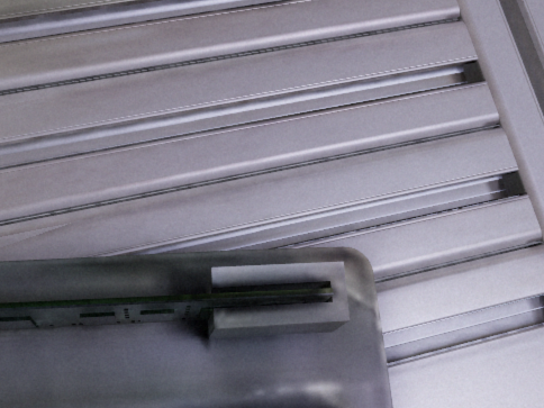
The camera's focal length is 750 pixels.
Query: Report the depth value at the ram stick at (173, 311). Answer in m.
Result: 0.185
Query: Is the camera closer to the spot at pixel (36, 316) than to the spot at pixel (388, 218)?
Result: Yes.
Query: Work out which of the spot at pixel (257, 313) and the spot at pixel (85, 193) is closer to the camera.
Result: spot at pixel (257, 313)
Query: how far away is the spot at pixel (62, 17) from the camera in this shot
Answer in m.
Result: 0.243
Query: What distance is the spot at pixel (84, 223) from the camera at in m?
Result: 0.215
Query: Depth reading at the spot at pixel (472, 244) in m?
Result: 0.233
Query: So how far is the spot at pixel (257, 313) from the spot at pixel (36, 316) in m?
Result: 0.053
